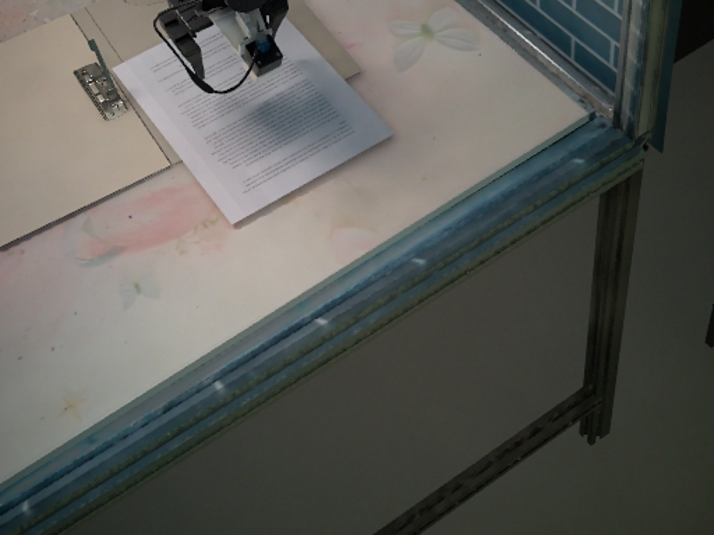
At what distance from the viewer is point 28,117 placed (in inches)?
58.72

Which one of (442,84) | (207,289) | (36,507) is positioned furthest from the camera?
(442,84)

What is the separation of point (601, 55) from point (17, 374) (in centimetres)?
73.3

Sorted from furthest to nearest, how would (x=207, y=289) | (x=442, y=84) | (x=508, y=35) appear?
(x=508, y=35)
(x=442, y=84)
(x=207, y=289)

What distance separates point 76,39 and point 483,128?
0.523 m

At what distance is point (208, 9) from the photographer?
53.91 inches

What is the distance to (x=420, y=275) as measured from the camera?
132.7 cm

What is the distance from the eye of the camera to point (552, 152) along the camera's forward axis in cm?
140.7

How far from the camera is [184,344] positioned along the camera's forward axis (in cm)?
128.5

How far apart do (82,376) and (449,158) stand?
0.457 m

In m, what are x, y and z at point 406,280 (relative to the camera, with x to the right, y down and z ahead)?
(0.051, 0.014, 1.322)

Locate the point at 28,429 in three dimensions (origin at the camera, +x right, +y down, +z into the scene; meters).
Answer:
(-0.320, 0.159, 1.243)

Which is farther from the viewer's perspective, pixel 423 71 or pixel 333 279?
pixel 423 71

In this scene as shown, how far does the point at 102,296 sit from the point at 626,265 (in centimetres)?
69.8

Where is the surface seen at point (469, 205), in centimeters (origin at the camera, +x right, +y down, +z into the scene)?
(12.1, -6.7, 137.3)

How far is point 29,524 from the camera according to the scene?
1.205 metres

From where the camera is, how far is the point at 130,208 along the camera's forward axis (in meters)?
1.399

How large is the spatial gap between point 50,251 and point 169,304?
15.8cm

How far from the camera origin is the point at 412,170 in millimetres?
1391

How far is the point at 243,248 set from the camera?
135.0 cm

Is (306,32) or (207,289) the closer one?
(207,289)

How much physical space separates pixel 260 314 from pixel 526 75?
42.7 cm

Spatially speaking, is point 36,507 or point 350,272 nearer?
point 36,507
